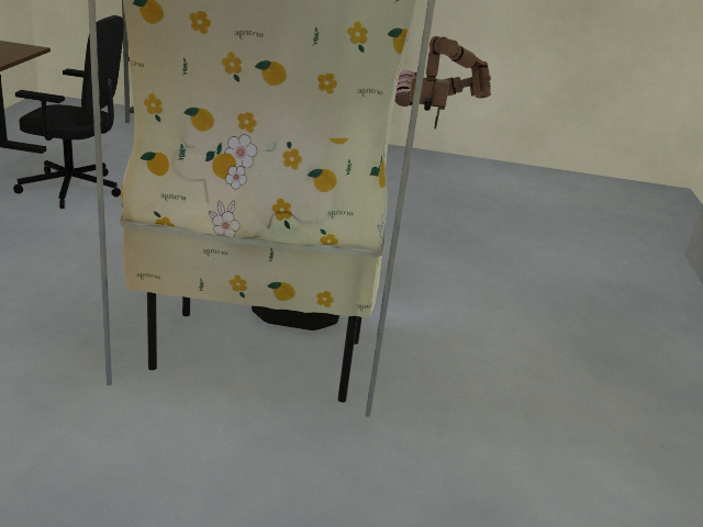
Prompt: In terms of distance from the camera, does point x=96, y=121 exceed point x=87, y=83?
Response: no

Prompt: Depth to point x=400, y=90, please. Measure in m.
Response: about 3.20 m

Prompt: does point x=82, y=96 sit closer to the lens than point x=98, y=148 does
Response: no

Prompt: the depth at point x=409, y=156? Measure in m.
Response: about 2.59 m

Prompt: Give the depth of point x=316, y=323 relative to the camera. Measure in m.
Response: about 3.64 m

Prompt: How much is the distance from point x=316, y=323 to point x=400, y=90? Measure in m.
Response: about 1.19 m

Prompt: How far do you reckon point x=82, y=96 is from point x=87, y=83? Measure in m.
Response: about 0.08 m

